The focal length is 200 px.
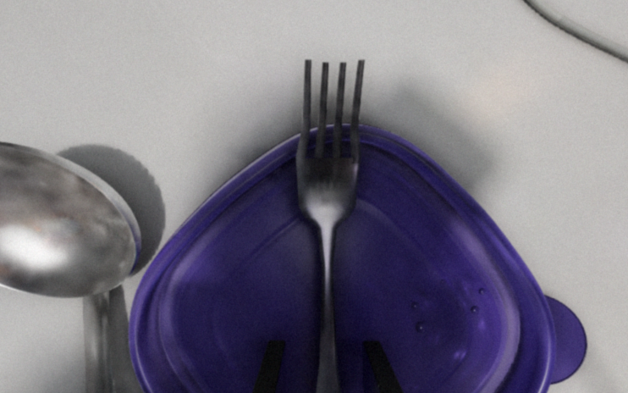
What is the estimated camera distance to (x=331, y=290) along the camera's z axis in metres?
0.089

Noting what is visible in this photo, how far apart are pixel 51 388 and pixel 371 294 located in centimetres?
16.0

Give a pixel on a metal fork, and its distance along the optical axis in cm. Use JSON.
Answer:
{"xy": [334, 198], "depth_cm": 8.8}

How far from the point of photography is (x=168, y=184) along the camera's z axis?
0.311 ft

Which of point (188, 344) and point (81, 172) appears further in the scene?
point (188, 344)

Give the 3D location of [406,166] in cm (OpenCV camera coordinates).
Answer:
(4.4, -1.5, 9.5)

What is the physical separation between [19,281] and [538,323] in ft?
0.735

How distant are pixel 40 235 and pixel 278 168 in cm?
11.0

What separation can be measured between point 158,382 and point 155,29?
16.2 centimetres

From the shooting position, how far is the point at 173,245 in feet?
0.270

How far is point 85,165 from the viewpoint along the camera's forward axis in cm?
9.4

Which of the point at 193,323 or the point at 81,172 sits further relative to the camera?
the point at 193,323

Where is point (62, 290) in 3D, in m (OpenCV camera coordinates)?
(-0.112, 0.042, 0.087)

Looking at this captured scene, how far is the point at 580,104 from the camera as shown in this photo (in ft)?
0.320

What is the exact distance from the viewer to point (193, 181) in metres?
0.095

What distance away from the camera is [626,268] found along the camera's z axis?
0.098 meters

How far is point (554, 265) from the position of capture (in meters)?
0.097

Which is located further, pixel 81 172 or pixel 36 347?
pixel 36 347

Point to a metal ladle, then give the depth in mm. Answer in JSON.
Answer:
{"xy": [35, 196], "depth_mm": 82}
